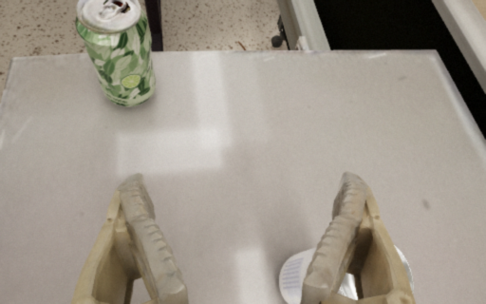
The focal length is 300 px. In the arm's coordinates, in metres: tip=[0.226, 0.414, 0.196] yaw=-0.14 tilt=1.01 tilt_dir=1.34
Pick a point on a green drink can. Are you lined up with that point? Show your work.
Green drink can: pixel (115, 28)
Spot straight below the gripper: (222, 226)
Error right in the image: about -0.106 m
Error up in the image: about 0.141 m
Image right, in the arm's axes = (cos(yaw), sin(yaw)) = (cos(-0.14), sin(-0.14)) = (0.990, -0.140)
Image up, in the arm's axes = (-sin(yaw), cos(yaw)) = (0.140, 0.990)
Move = error right * image right + error up * image up = -0.106 * (0.990, -0.140) + 0.141 * (0.140, 0.990) = (-0.085, 0.154) m
Target = tip + move = (0.226, 0.414) + (-0.085, 0.154) = (0.141, 0.568) m
Distance to move = sqrt((-0.085)^2 + 0.154^2) = 0.176 m
Lined up (within 0.02 m)? 0.176 >= 0.02, so no
